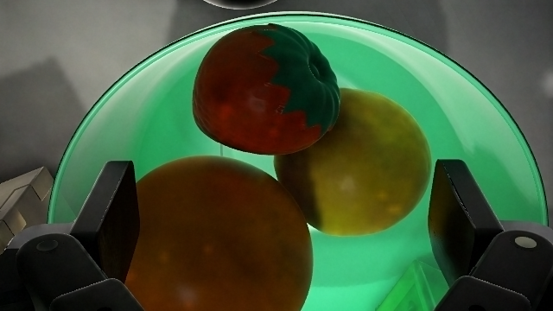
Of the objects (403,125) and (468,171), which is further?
(403,125)

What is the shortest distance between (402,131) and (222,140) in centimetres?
6.2

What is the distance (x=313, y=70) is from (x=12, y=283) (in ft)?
0.36

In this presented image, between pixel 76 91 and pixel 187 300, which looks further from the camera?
pixel 76 91

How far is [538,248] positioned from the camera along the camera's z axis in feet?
0.40

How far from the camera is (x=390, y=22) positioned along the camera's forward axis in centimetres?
25.0

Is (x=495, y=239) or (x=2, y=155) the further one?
(x=2, y=155)

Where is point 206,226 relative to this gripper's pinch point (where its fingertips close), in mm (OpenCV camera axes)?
(-23, 15, 18)

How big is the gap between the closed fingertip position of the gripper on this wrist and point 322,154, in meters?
0.04

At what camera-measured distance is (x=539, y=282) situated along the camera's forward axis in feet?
0.37

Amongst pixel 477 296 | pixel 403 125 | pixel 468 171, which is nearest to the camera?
pixel 477 296

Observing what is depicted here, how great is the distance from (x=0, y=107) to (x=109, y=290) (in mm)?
189

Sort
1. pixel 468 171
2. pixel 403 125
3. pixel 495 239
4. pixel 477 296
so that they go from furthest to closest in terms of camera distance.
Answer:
pixel 403 125 > pixel 468 171 > pixel 495 239 > pixel 477 296

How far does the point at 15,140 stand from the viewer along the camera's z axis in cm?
27.2

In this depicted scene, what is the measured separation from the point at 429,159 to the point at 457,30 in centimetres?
5.5

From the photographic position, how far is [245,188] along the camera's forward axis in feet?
0.68

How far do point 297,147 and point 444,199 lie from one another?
0.200 ft

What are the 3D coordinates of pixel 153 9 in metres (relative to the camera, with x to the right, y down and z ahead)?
(-0.047, -0.056, 0.249)

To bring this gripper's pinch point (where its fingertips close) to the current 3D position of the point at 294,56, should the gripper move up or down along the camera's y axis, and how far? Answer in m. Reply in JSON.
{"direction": "up", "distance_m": 0.035}

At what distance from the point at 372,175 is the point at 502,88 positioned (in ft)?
0.27

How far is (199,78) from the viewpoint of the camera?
0.651 ft

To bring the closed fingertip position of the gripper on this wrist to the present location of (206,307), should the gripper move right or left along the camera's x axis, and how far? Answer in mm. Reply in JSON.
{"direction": "left", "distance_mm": 23}

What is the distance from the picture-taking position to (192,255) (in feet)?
0.63

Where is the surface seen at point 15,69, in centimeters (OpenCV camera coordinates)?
(-10.5, -3.4, 25.9)

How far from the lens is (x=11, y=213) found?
0.24 metres

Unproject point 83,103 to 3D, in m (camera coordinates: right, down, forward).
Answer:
(-0.079, -0.021, 0.265)

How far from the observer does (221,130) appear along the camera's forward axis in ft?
0.66
